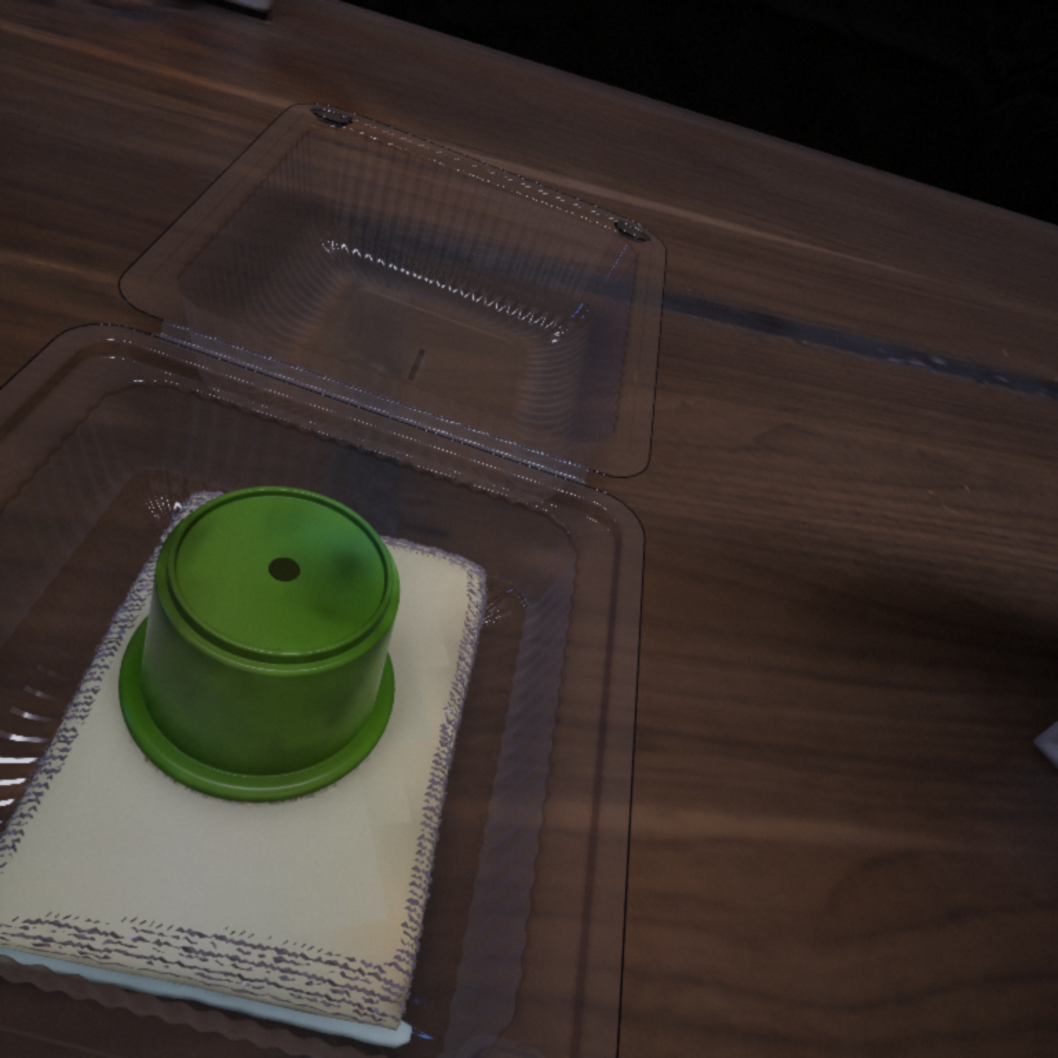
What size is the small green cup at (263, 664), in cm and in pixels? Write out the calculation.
True size ≈ 5.5 cm
Opposite edges: (217, 798), (322, 496)
Size in the image = √((322 - 217)² + (798 - 496)²) = 320 px
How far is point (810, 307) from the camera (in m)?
0.44
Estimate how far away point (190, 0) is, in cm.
46.1
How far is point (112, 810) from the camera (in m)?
0.15
